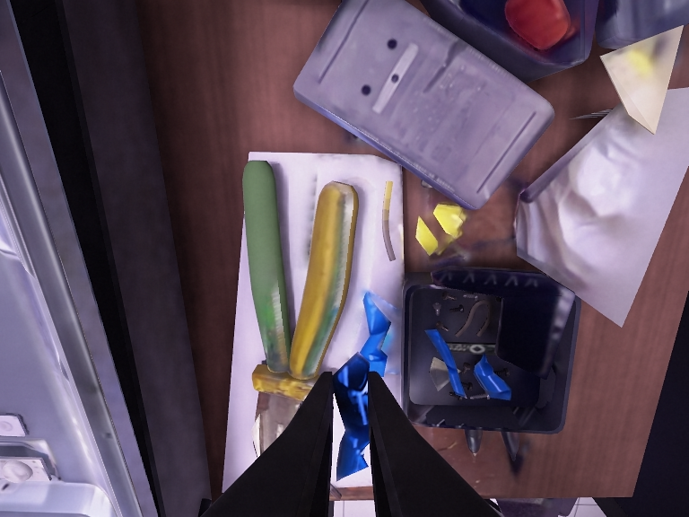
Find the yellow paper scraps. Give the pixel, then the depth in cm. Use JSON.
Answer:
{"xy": [442, 214], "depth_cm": 18.9}

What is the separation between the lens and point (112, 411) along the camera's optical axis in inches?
4.59

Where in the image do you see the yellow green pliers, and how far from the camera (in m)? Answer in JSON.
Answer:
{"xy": [331, 229], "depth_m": 0.155}

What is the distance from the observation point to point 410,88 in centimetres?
15.7

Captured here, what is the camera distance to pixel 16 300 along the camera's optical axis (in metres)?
0.135

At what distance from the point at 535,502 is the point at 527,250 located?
96.3 centimetres

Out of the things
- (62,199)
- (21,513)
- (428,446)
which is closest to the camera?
(428,446)

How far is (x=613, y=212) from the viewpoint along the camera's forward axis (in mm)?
146

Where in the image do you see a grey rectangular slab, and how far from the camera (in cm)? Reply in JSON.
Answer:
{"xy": [432, 109], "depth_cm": 15.8}

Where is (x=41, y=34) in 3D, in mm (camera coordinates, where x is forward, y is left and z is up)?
(159, 153, 113)

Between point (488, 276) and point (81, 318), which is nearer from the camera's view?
point (81, 318)

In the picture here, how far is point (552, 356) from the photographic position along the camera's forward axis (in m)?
0.165

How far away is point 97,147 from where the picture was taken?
116 millimetres

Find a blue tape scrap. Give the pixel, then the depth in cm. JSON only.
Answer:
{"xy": [346, 376], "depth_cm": 10.0}

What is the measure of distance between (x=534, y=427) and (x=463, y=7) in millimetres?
226

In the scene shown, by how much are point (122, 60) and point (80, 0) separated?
3.0 centimetres

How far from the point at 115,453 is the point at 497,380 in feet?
0.644

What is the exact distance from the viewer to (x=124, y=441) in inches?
4.87

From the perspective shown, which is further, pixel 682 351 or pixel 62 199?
pixel 682 351

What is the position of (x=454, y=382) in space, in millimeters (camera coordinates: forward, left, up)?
(194, -68, -77)

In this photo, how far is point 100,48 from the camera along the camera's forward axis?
122 mm
